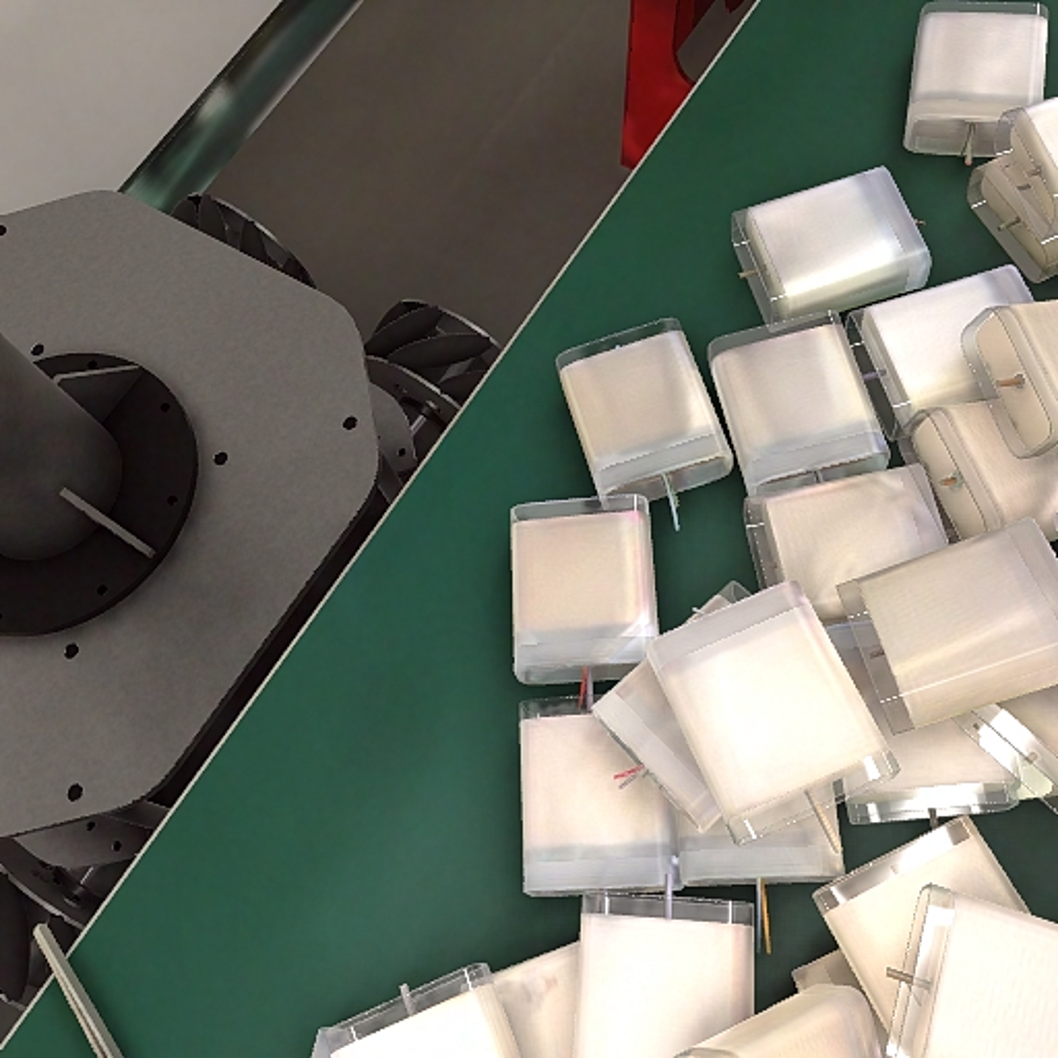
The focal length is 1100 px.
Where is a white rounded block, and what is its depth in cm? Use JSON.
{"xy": [724, 670], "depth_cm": 26.1}
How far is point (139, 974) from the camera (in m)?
0.309
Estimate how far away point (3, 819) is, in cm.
79.8
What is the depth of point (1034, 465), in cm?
29.6
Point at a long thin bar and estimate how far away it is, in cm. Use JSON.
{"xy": [87, 1011], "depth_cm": 30.2}
